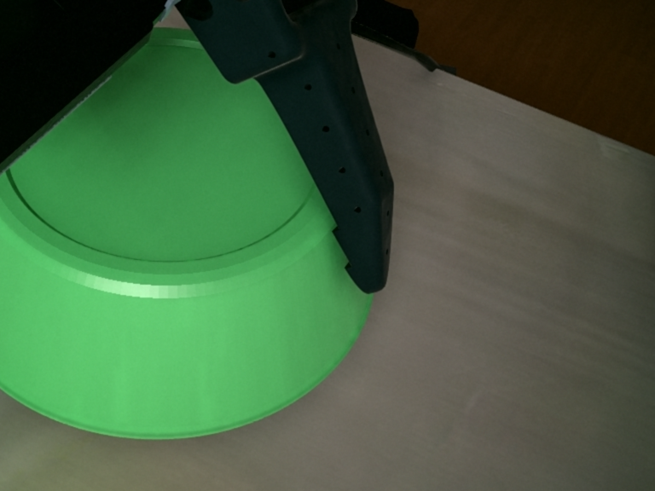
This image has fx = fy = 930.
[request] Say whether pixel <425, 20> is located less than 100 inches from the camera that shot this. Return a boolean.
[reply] true
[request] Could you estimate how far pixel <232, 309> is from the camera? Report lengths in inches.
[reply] 7.9
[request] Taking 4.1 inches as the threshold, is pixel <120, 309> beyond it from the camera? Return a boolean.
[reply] true
